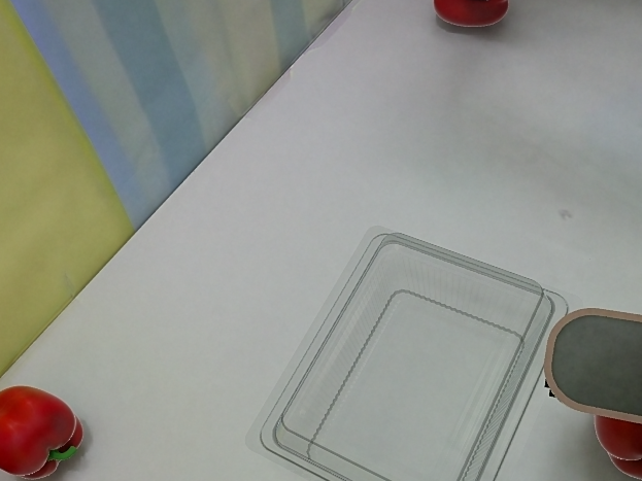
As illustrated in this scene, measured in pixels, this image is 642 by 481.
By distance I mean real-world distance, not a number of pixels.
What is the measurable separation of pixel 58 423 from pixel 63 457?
0.103 feet

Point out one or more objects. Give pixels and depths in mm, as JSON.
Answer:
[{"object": "clear plastic box", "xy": [427, 399], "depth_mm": 555}]

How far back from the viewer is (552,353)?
404 millimetres

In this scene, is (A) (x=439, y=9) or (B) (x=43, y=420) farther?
(A) (x=439, y=9)

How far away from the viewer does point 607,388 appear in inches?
15.49

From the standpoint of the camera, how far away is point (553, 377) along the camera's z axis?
1.316 ft

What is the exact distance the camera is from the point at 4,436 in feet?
1.930

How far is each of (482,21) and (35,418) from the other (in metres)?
0.611

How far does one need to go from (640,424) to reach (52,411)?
441 millimetres

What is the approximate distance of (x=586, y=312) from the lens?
1.325 feet

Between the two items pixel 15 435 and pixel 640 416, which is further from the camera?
pixel 15 435

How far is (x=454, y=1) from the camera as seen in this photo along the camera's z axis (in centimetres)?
84.4

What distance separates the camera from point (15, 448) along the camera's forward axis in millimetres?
586

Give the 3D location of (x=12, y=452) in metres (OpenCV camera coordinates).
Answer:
(-0.240, 0.166, 0.586)

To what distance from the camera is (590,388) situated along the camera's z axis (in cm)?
39.5

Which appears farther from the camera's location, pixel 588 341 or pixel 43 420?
pixel 43 420

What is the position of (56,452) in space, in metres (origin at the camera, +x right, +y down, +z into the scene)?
(-0.218, 0.175, 0.622)

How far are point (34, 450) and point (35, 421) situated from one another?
0.022 meters
